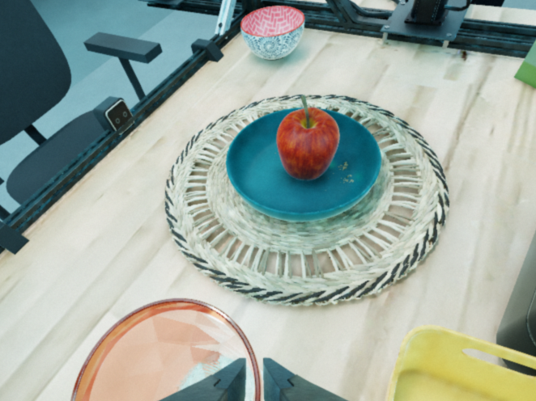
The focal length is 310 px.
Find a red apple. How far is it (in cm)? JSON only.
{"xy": [313, 135], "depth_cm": 34.8}
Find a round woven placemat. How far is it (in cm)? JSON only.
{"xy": [298, 290], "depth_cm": 33.9}
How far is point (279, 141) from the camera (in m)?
0.370
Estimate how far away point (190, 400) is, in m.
0.095
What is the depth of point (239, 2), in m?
0.759
